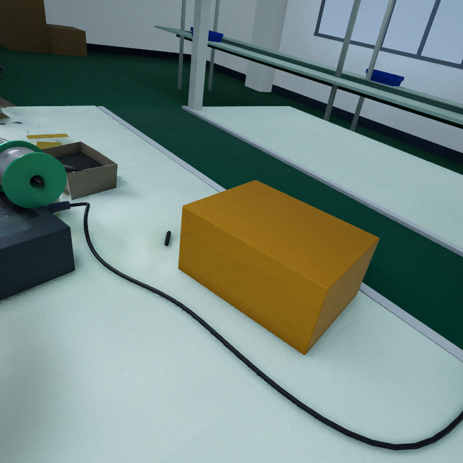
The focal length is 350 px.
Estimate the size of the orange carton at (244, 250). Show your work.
Physical span ≈ 26.3 cm
Endpoints: (181, 221), (351, 300)
Apparent span = √((351 − 181)² + (300 − 221)²) = 187 px
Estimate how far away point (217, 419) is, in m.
0.353
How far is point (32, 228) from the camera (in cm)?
44.0
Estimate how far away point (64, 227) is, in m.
0.453
